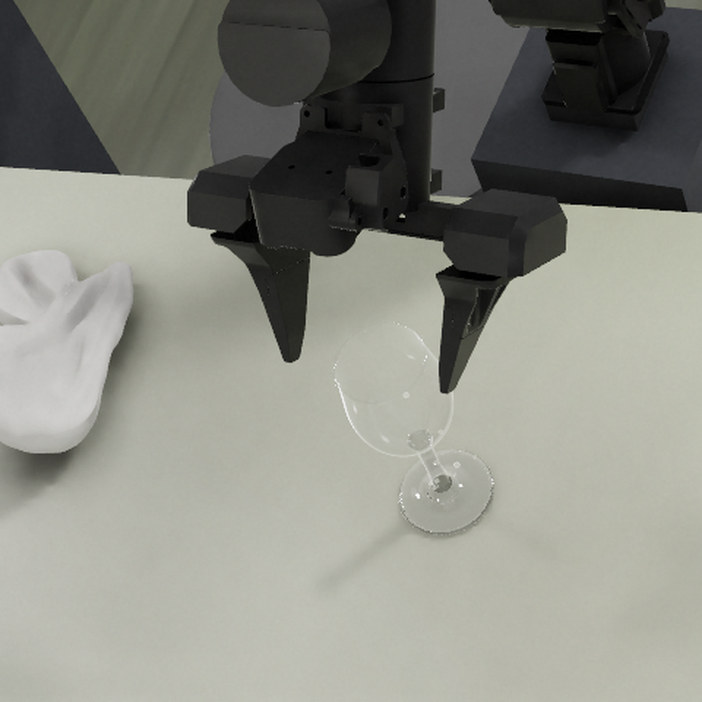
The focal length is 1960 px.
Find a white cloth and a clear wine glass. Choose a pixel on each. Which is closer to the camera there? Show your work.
White cloth: pixel (63, 376), depth ≈ 121.2 cm
Clear wine glass: pixel (397, 411), depth ≈ 100.0 cm
Comparison: 100.0 < 121.2
Answer: clear wine glass
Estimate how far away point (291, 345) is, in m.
1.015
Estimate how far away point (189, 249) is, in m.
1.284
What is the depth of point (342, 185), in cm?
89.5
